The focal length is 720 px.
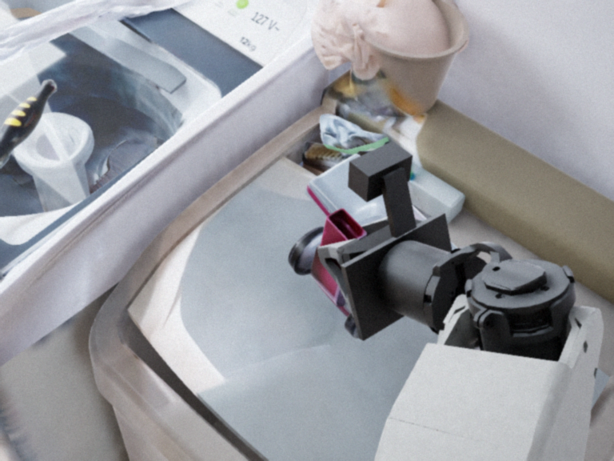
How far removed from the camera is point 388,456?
0.402m

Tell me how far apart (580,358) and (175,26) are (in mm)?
780

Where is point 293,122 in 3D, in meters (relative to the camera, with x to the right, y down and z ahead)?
(-0.018, -0.150, 1.003)

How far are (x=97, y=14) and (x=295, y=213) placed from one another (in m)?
0.414

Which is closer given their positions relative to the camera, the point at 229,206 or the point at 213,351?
the point at 213,351

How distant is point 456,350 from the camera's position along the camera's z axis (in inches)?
17.27

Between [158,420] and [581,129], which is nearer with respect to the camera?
[158,420]

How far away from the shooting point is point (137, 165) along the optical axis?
857 millimetres

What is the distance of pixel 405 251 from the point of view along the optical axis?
543mm

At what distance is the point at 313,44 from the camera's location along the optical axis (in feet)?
3.037

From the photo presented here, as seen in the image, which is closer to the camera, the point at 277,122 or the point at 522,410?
the point at 522,410

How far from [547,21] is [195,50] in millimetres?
459

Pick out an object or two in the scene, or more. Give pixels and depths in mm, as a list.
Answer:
- beige tub (384, 70): 890 mm

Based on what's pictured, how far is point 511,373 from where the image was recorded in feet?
1.343

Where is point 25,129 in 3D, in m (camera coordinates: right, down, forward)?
(-0.332, -0.119, 0.855)

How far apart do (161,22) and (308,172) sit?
1.057ft

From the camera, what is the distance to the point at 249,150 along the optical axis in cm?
95.1

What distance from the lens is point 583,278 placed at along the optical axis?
33.82 inches
